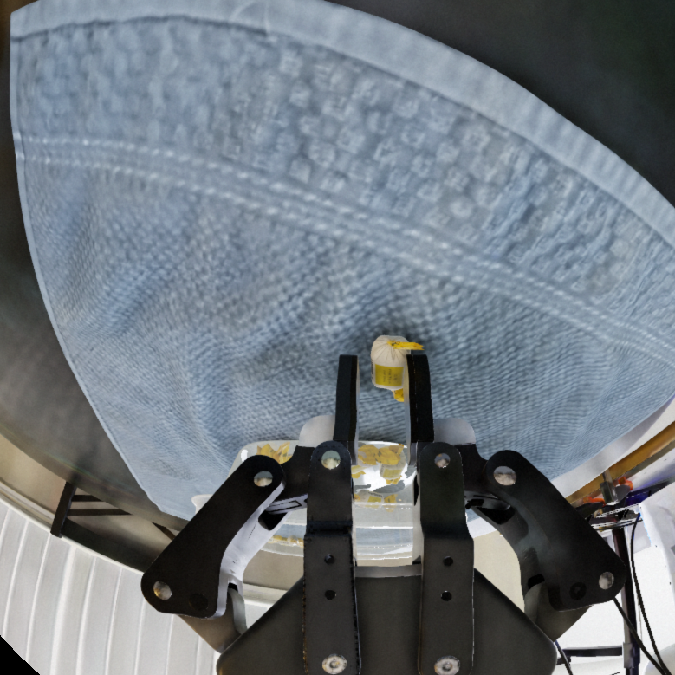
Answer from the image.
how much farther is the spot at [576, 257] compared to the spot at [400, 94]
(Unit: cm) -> Around 2.8 centimetres.
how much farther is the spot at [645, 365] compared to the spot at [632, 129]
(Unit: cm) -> Around 7.6 centimetres.
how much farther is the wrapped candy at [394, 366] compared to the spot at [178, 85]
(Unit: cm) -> Around 5.1 centimetres.
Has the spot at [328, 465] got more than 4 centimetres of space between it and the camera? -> Yes.
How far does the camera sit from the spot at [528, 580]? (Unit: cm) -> Around 7.6 centimetres.
